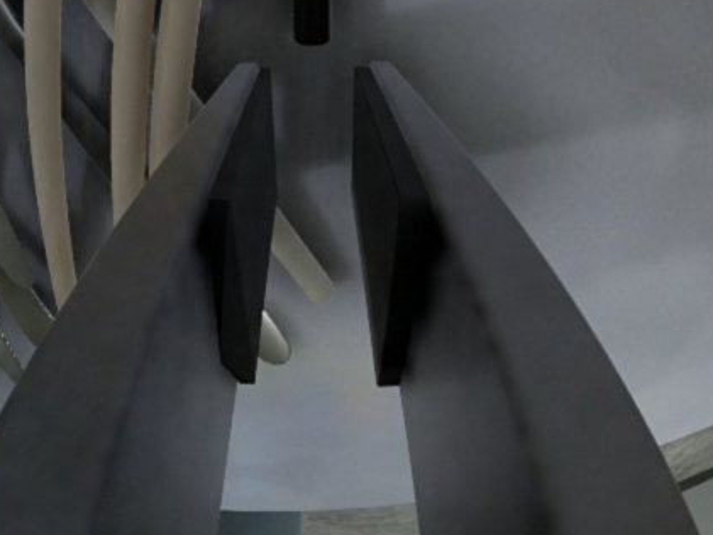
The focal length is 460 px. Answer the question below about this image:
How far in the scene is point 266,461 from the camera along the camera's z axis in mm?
188

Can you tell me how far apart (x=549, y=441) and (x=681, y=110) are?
0.122 meters

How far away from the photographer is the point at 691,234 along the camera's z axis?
0.127 metres

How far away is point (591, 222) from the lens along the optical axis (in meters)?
0.120

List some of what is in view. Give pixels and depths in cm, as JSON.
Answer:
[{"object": "black chopstick", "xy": [309, 29], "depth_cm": 7.2}]

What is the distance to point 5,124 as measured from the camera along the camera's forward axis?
3.43 inches

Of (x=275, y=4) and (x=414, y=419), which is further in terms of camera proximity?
(x=275, y=4)

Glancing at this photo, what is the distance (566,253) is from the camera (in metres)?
0.126

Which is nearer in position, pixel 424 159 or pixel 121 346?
pixel 121 346

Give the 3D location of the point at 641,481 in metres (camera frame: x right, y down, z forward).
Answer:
(0.015, 0.011, 0.019)

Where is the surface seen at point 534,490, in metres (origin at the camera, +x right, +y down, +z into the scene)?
(0.009, 0.011, 0.021)

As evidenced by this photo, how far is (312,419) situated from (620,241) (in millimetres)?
123

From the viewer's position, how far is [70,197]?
0.335ft

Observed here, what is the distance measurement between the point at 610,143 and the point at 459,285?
9.7 centimetres

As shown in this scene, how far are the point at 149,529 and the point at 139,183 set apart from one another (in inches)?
3.06

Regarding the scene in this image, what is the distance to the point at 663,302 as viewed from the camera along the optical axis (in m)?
0.146

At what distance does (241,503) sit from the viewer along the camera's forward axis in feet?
0.722

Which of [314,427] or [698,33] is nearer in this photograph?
[698,33]
